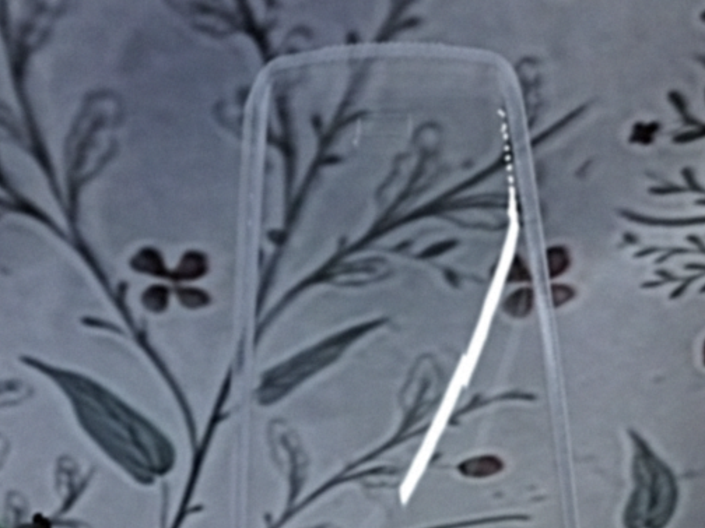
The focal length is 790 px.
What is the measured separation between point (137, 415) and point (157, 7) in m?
0.077

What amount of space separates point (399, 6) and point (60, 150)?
0.193 feet

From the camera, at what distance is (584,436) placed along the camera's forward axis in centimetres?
14.8

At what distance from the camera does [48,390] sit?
153mm

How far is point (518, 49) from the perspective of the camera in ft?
0.378

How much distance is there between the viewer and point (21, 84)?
4.90 inches

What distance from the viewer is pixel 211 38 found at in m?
0.118

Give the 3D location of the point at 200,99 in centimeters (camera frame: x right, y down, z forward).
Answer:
(-2.3, -2.5, 12.3)

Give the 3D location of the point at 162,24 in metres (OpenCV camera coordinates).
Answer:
(-0.028, -0.036, 0.118)

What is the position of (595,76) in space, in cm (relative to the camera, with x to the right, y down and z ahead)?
(3.6, -2.8, 11.6)

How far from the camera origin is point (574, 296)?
13.4 cm

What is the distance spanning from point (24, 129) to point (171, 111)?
2.4cm

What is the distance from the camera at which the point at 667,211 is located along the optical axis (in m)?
0.125

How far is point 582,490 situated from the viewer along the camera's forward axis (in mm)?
154

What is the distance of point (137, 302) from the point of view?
0.142 m

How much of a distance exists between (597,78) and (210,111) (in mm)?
59
